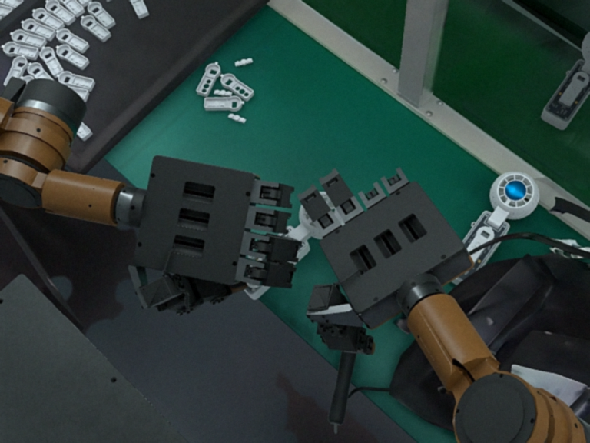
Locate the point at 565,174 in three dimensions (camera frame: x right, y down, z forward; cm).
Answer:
(37.2, -6.4, 108.0)

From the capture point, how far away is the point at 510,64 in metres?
1.160

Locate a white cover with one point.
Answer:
[213, 105]

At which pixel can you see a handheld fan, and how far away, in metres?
(555, 107), 1.095 metres

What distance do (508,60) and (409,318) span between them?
57.8 cm

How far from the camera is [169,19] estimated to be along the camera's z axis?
1202mm

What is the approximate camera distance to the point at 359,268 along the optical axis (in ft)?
2.661

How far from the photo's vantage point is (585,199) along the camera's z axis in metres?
1.063

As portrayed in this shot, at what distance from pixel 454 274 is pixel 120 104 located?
0.594 meters

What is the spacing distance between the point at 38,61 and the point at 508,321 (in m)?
0.776

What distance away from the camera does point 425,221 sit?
2.627 feet

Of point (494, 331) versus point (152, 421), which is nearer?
point (494, 331)

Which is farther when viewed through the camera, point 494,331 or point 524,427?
point 494,331

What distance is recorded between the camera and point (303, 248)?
1.007 metres

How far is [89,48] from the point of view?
1.187m

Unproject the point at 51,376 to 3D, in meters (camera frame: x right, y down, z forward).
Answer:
(-0.409, 0.259, 1.314)

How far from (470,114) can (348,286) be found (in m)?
0.444

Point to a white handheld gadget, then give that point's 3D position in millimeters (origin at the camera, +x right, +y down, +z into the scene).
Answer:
(509,193), at (273, -36, 999)

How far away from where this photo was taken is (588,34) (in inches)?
44.06

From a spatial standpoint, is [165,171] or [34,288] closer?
[165,171]
